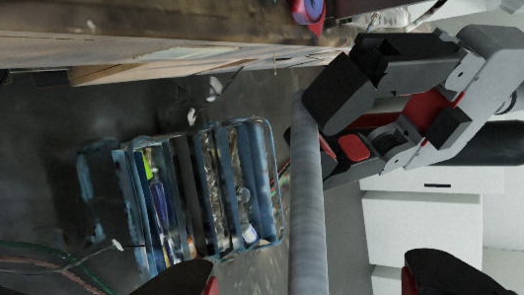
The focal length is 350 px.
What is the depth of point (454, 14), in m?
1.158
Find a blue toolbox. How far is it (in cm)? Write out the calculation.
Location: (215, 220)
Edges: (189, 131), (218, 259)
Apparent size = √((218 − 189)² + (259 − 131)²) = 131 px
True size ≈ 41.3 cm
Depth = focal length × true size ÷ apparent size = 350 × 41.3 ÷ 131 = 110.3 cm
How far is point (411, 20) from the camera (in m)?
1.220
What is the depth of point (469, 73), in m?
0.333
